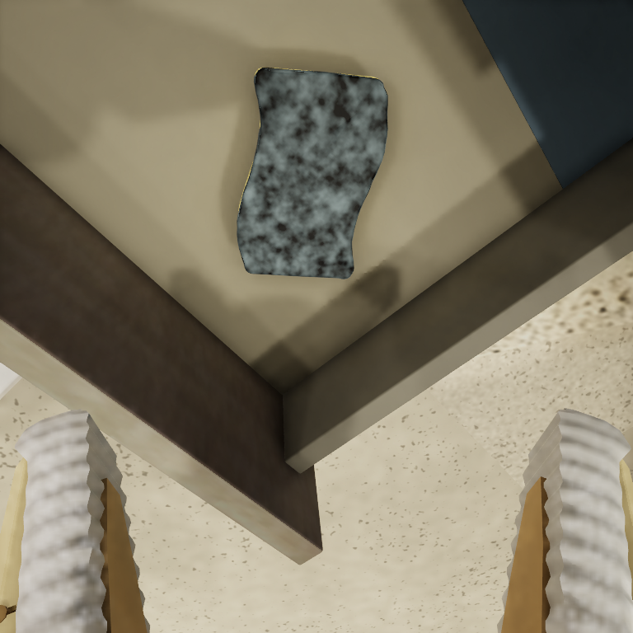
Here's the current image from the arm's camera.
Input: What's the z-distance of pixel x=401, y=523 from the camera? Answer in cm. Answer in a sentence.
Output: It's roughly 140.8 centimeters from the lens.
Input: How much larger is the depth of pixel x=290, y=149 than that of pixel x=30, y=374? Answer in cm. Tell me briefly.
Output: About 5.0 centimeters.
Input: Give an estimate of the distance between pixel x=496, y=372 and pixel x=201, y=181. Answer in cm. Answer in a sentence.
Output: The distance is about 106.3 centimeters.
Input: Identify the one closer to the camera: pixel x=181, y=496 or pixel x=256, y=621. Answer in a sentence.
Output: Pixel x=181, y=496 is in front.
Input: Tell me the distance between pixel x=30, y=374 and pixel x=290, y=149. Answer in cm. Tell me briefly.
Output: Close to 16.5 centimeters.
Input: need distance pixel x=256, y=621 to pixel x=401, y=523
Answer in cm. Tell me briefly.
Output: Just about 65.6 centimeters.
